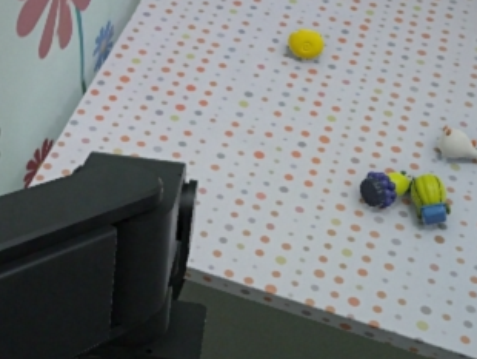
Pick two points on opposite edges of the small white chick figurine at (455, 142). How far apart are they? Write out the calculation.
True span: about 3.7 cm
Edge pixels: (438, 141), (476, 144)
Span in the image = sqrt((476 - 438)^2 + (144 - 141)^2) = 38 px
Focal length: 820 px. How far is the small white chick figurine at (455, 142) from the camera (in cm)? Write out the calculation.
Distance from the camera = focal length * true span / span in the image = 820 * 3.7 / 38 = 79.8 cm
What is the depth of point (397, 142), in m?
0.818
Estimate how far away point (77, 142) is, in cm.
81.1
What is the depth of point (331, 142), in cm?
81.6
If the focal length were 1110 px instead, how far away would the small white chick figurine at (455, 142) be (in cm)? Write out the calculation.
Distance from the camera = focal length * true span / span in the image = 1110 * 3.7 / 38 = 108.1 cm
